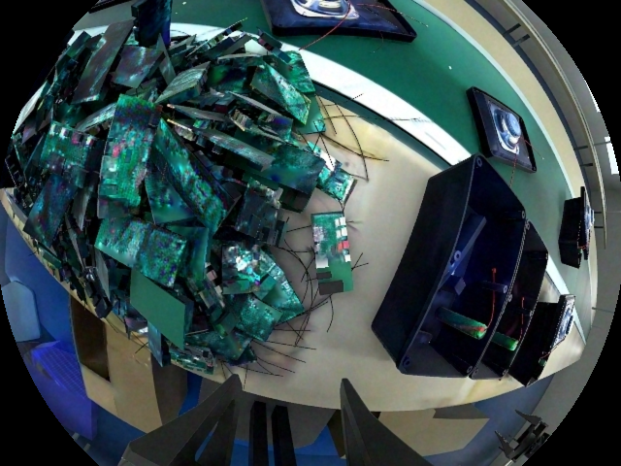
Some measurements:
point (375,240) depth (from camera) (millimeters):
238
further back: the green circuit board at (336,242) or the loose circuit board at (70,188):
green circuit board
real distance the black speaker housing at (493,138) to the green circuit board at (336,242) (millimeters):
349
the black speaker housing at (493,138) distance to camera (millimeters):
259
camera range to point (162,316) (millimeters):
114
